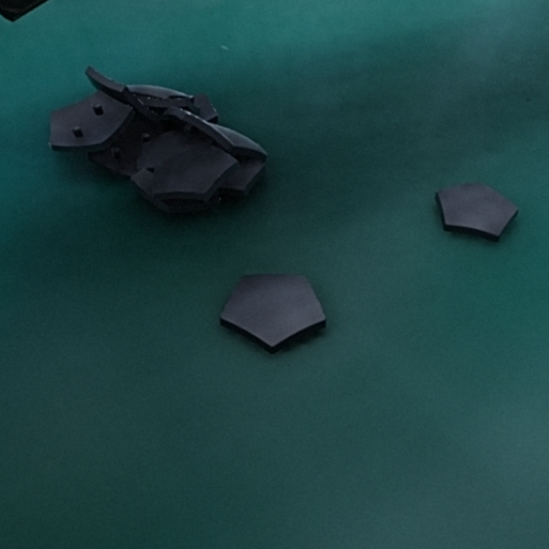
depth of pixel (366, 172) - 7.7 inches
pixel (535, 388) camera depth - 5.5 inches
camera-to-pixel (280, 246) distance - 6.6 inches
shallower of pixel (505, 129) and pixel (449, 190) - pixel (449, 190)
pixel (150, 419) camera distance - 5.0 inches
